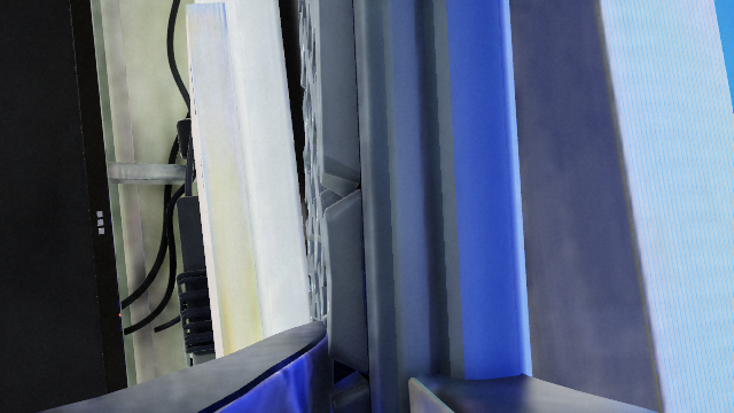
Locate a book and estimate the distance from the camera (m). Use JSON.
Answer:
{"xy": [212, 139], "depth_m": 0.323}

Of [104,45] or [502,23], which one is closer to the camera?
[502,23]

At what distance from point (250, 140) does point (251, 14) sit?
0.05 m

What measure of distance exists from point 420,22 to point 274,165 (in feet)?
0.69

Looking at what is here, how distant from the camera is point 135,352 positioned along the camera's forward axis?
699 mm

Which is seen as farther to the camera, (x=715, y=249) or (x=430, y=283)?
(x=715, y=249)

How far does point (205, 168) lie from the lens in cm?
32.0

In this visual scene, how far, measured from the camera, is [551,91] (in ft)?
0.56

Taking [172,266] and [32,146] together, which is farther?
[172,266]

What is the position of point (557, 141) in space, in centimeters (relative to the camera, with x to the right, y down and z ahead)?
(4.3, -1.4, 17.1)

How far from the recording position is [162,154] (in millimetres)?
727

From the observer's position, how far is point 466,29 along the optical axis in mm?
81

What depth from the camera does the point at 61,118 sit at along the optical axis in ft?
2.00

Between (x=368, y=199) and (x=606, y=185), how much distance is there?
0.08 metres

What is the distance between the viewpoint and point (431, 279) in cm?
8.1

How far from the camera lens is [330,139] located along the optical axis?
0.10 metres

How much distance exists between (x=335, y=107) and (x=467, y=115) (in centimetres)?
2.3

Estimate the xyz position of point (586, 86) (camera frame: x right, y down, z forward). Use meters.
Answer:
(0.045, -0.024, 0.157)
